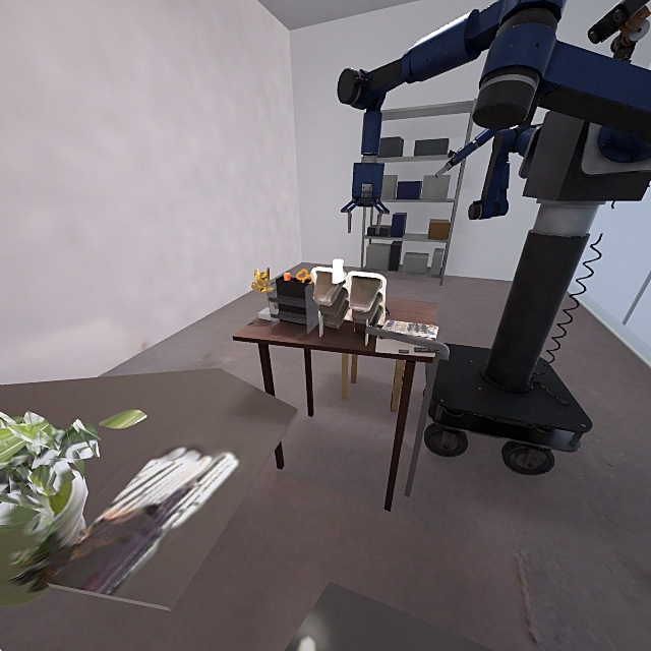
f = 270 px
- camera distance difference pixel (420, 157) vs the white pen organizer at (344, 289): 204 centimeters
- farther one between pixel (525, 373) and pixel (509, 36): pixel (525, 373)
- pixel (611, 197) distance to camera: 70 centimeters
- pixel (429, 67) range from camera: 49 centimeters
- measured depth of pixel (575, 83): 38 centimeters
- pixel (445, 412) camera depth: 112 centimeters
